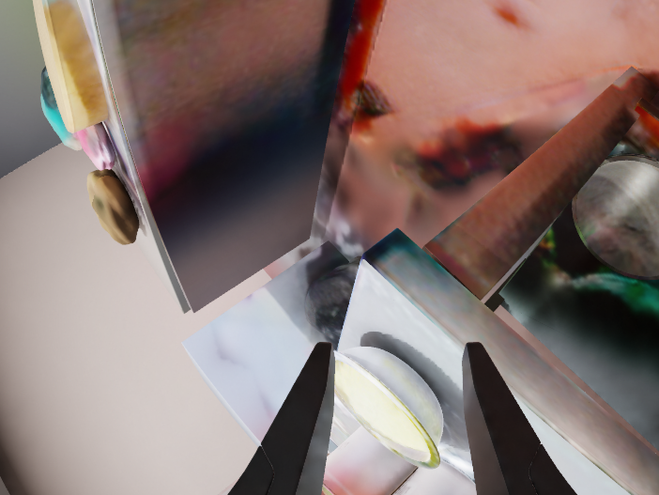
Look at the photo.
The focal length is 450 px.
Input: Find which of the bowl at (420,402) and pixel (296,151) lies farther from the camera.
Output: pixel (296,151)
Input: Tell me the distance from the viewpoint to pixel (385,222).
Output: about 1.80 m
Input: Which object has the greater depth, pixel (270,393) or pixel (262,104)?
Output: pixel (270,393)
